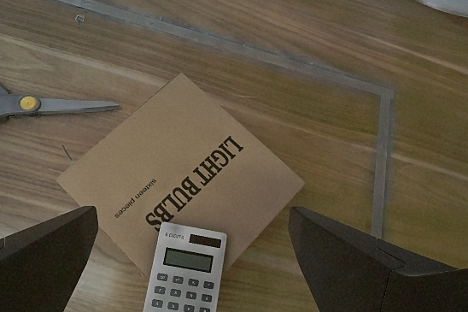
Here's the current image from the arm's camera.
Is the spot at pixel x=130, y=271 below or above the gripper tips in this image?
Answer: In the image, the spot at pixel x=130, y=271 is below the gripper tips.
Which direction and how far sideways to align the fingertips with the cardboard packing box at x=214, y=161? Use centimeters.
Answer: Roughly 1.6 cm right for the cardboard packing box at x=214, y=161.
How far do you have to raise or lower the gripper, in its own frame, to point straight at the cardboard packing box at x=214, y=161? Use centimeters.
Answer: The TCP, moving up or down in the tool frame to center on the cardboard packing box at x=214, y=161, needs to go 2.2 cm down.
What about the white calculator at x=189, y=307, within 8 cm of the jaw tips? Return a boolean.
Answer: false
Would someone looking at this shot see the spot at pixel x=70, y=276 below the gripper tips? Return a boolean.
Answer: True.
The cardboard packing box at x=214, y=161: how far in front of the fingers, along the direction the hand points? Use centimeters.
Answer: It's 14.5 cm.
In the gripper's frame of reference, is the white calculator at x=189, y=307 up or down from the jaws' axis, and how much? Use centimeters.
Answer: The up/down offset of the white calculator at x=189, y=307 from the tool axis, in the tool frame, is 11.4 cm down.
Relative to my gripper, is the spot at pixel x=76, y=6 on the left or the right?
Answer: Should be left.
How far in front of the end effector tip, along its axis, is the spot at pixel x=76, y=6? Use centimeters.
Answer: Something like 32.2 cm.
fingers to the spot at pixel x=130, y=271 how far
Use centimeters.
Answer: It's 22.5 cm.
